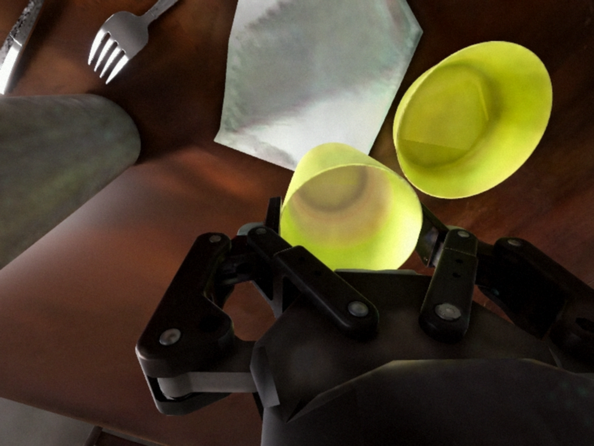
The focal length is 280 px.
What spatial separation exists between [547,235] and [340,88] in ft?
1.004

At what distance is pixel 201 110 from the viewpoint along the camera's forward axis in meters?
0.260

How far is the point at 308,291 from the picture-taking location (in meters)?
0.086

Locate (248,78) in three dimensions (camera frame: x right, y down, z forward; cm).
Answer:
(-4.2, -12.5, 24.4)

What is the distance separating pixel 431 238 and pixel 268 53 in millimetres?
201

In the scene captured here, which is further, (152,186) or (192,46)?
(152,186)

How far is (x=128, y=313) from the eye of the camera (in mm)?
383

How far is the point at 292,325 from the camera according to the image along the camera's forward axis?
0.263 feet

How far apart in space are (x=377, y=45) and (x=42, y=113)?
24.5cm

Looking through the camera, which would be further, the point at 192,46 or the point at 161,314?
the point at 192,46

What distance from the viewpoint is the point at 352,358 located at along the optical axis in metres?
0.071

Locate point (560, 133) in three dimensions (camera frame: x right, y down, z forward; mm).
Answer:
(259, -88, 277)

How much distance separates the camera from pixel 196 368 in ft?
0.242

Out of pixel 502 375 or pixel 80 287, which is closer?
pixel 502 375

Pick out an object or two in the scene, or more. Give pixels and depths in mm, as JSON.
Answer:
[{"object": "yellow bowl", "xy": [449, 143], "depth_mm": 276}, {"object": "silver utensil", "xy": [130, 30], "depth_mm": 216}]

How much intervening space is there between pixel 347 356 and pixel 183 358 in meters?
0.041

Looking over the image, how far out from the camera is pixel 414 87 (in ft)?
0.695

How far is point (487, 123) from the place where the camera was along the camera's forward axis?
267 millimetres
